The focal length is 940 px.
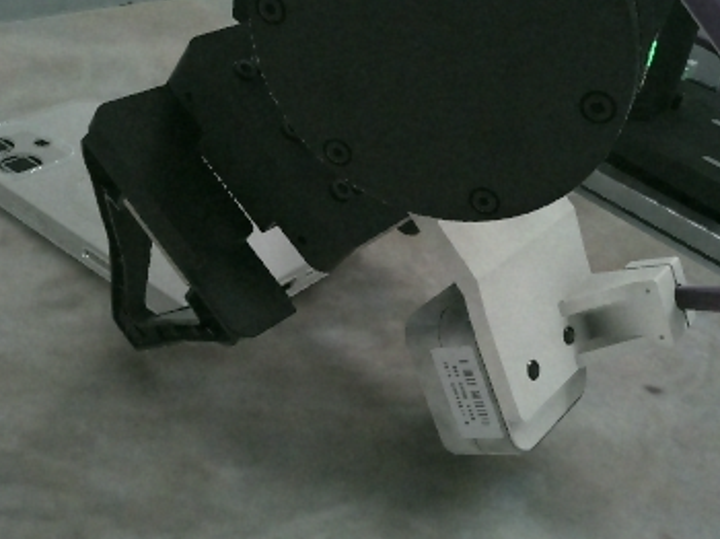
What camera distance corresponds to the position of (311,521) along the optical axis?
251 millimetres

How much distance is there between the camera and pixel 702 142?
428 mm

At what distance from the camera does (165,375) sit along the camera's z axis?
0.290 metres

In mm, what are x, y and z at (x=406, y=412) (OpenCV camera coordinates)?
(14, 44, 289)

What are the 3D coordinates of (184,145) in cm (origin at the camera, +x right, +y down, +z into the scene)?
(-4.4, -3.1, 23.7)

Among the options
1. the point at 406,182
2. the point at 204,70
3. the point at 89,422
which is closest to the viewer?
the point at 406,182

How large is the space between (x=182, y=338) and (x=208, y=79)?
0.080 m

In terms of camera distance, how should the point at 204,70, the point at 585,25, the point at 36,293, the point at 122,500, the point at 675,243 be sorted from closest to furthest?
the point at 585,25, the point at 204,70, the point at 122,500, the point at 36,293, the point at 675,243

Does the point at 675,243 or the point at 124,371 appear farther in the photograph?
the point at 675,243

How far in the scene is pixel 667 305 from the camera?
24.5cm

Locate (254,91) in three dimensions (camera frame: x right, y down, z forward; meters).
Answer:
(-0.026, -0.043, 0.228)

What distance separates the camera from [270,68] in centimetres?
14.3

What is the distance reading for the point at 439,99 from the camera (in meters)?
0.134

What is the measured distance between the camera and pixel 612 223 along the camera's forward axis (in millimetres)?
397

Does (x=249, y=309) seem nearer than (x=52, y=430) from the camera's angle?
Yes

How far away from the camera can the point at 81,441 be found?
0.265m

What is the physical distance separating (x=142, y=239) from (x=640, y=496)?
16.1cm

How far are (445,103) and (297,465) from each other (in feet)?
0.515

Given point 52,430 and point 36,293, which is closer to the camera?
point 52,430

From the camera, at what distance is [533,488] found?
26.9 centimetres

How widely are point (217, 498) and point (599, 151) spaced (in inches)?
6.44

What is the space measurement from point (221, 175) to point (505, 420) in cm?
9.4

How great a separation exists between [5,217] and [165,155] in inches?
5.64
